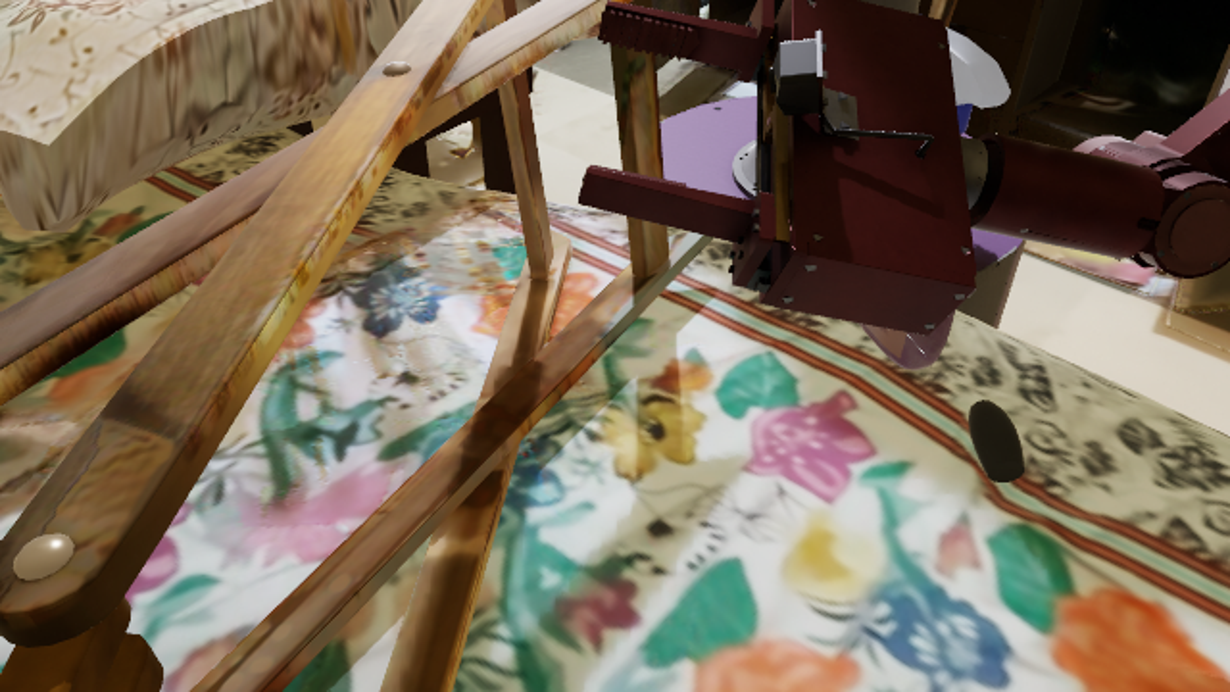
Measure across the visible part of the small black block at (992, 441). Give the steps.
Real size ≈ 3.1 cm
Opposite edges: (974, 448), (1018, 433)
Size in the image = √((1018 - 974)² + (448 - 433)²) = 46 px
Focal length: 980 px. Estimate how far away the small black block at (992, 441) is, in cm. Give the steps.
Distance from the camera = focal length × real size / size in the image = 980 × 3.1 / 46 = 66.0 cm
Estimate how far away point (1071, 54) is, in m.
2.098
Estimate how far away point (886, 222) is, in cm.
42.5
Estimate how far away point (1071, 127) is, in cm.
195.5
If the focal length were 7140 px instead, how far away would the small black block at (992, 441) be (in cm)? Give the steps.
Distance from the camera = focal length × real size / size in the image = 7140 × 3.1 / 46 = 481.2 cm
